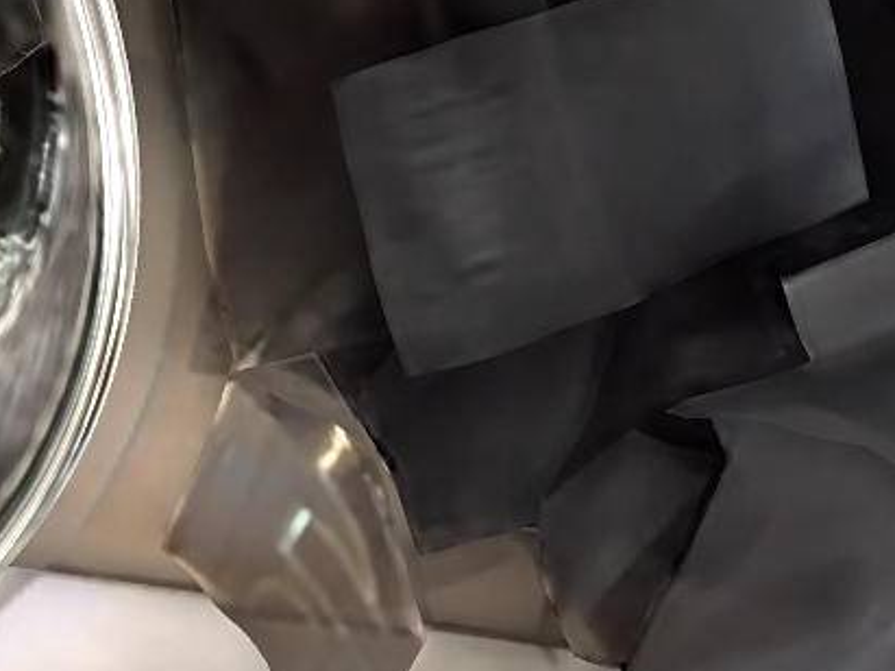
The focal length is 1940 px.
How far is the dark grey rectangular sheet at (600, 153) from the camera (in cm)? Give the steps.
Real size ≈ 6.7 cm
Endpoints: (364, 234), (844, 70)
Size in the image = √((844 − 364)² + (234 − 70)²) = 507 px
Depth = focal length × real size / size in the image = 1940 × 6.7 / 507 = 25.6 cm
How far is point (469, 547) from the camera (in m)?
0.342
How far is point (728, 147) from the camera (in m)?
0.252
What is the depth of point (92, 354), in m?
0.268
